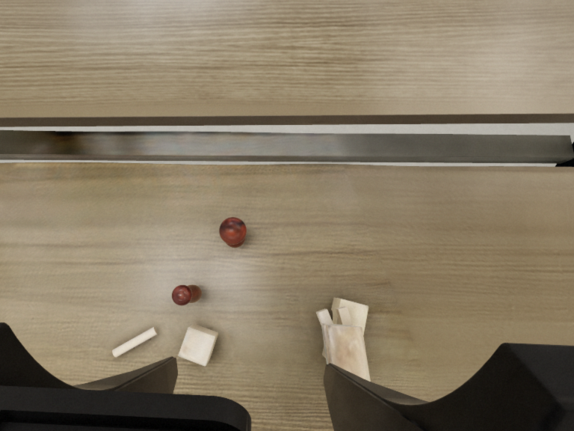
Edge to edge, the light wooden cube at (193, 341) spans 3.0 cm.
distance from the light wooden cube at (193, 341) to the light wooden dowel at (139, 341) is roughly 6.4 cm
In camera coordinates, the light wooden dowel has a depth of 34.3 cm.
